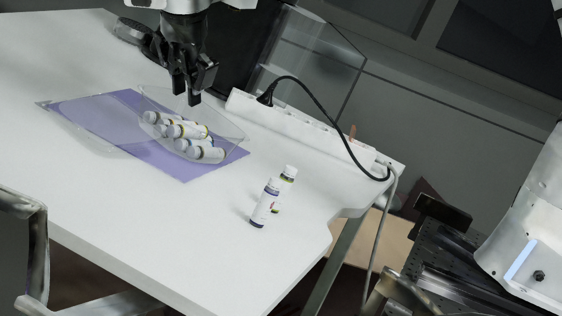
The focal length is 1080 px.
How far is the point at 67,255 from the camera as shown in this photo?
9.944 feet

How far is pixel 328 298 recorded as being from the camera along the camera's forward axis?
116.89 inches

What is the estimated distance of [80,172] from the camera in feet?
4.942

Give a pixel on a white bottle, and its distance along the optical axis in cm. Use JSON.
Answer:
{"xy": [262, 215], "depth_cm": 160.5}

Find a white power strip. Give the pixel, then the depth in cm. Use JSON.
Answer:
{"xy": [284, 117], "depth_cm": 217.7}

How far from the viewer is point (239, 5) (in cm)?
163.6

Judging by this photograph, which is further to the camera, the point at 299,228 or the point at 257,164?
the point at 257,164

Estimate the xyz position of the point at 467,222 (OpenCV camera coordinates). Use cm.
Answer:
(33.9, 11.7, 196.3)

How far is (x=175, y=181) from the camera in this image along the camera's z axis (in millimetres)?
1645

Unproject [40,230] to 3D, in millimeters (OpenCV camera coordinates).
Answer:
(-258, 77, 1159)

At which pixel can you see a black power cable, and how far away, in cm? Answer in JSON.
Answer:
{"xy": [328, 116], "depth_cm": 210.3}

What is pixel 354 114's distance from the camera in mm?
3321

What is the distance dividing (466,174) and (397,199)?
0.433 metres

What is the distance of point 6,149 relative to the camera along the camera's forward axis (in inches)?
57.63

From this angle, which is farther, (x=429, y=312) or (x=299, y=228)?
(x=299, y=228)

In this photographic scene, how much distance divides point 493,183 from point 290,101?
2.507 feet

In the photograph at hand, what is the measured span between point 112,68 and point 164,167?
1.570ft

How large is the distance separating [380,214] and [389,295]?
54.24 inches

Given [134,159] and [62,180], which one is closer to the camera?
[62,180]

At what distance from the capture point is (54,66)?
6.337 ft
